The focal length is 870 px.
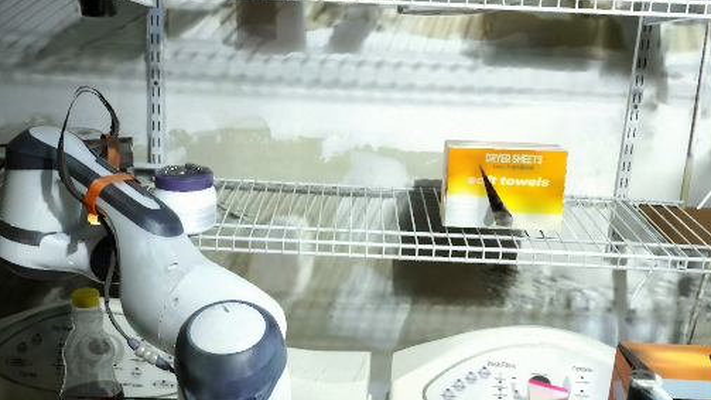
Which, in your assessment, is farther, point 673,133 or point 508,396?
point 673,133

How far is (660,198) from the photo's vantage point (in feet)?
5.356

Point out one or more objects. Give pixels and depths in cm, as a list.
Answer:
- yellow capped clear bottle [89, 376]: 126.2 cm
- orange box [506, 174]: 132.1 cm

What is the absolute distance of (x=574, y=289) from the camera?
1691 mm

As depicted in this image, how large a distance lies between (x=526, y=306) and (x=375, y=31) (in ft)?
2.004

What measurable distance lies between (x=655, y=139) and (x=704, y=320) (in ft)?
1.277

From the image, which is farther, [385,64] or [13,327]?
[385,64]

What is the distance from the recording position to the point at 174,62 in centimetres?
154.9

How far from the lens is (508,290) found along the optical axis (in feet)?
5.552

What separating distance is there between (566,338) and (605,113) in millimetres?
445

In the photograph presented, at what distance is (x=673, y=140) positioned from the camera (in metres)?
1.597

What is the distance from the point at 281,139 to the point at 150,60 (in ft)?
0.902

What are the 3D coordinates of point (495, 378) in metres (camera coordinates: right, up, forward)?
(0.219, -0.278, 1.366)

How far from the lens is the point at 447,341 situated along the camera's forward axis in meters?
1.426

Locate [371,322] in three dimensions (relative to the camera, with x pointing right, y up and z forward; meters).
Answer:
(0.030, -0.242, 1.716)

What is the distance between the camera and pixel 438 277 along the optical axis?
1.684 metres

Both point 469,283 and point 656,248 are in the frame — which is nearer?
point 656,248

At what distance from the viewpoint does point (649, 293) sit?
1694 mm
